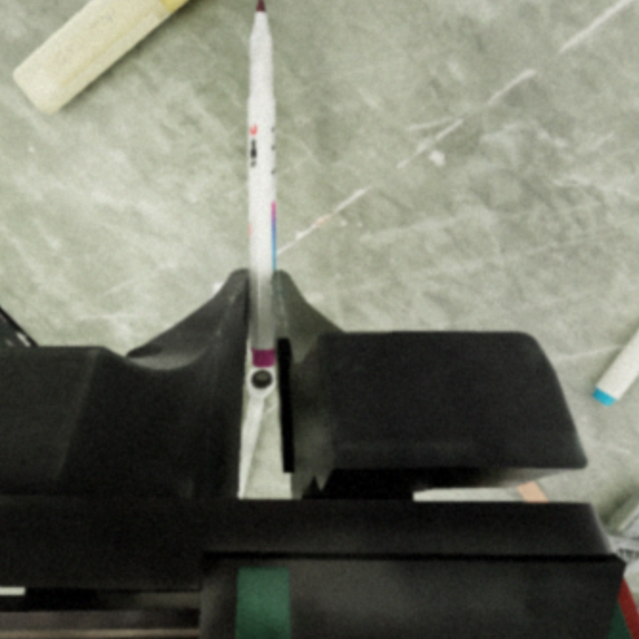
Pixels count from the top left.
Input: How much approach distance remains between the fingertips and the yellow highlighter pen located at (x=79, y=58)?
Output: 0.11 meters
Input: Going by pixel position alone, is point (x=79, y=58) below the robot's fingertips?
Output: No
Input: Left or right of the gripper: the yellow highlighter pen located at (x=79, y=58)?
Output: Left
